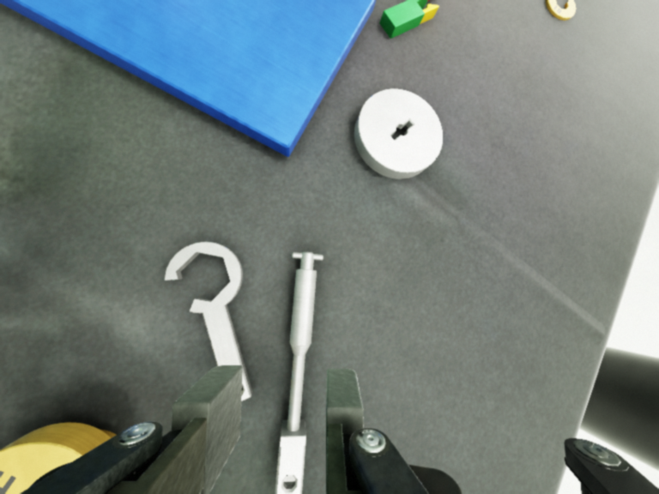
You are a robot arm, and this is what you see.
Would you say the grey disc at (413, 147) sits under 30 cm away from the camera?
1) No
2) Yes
2
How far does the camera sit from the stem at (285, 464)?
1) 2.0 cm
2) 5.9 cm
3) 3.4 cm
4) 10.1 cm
4
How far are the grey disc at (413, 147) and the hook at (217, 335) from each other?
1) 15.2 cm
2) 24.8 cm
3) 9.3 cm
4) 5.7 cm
1
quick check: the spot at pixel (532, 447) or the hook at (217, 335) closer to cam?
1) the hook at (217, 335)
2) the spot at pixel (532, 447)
1
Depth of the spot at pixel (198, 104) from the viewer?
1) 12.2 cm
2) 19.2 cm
1
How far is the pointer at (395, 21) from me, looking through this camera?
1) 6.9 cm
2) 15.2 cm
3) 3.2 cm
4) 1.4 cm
2
